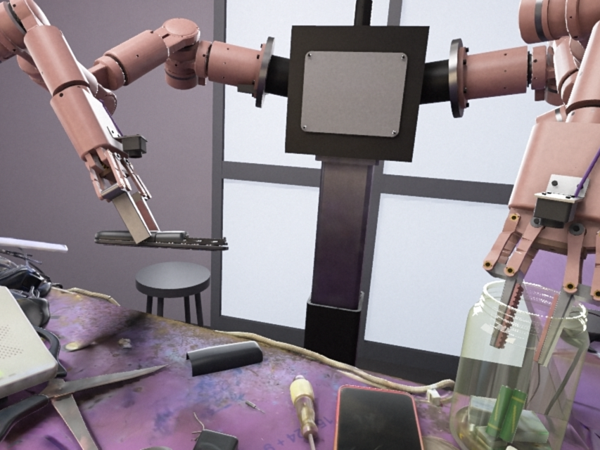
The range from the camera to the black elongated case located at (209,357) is 487 mm.
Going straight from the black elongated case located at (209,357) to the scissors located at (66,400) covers 149 mm.
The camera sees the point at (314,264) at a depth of 1094 mm.
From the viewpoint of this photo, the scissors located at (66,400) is 408 mm away.
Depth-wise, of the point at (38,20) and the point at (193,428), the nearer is the point at (193,428).
